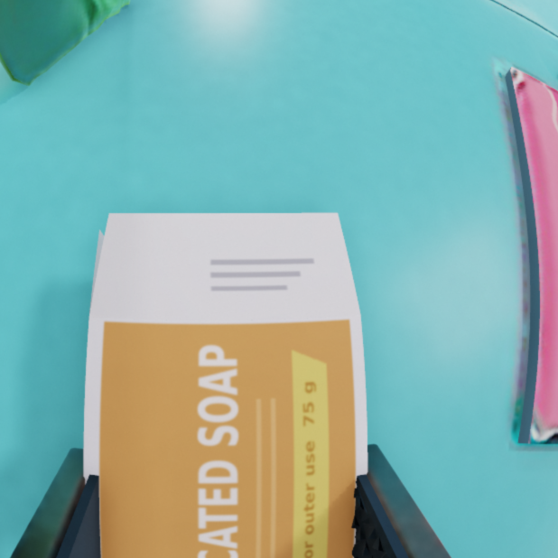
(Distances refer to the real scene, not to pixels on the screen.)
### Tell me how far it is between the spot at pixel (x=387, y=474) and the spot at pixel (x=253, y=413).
approximately 32 mm

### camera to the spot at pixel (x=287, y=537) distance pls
approximately 73 mm

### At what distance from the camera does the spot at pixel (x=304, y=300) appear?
approximately 87 mm

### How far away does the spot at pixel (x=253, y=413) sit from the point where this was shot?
approximately 78 mm

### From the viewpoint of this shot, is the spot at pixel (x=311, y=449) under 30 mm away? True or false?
false

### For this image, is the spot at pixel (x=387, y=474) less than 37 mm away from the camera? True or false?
false

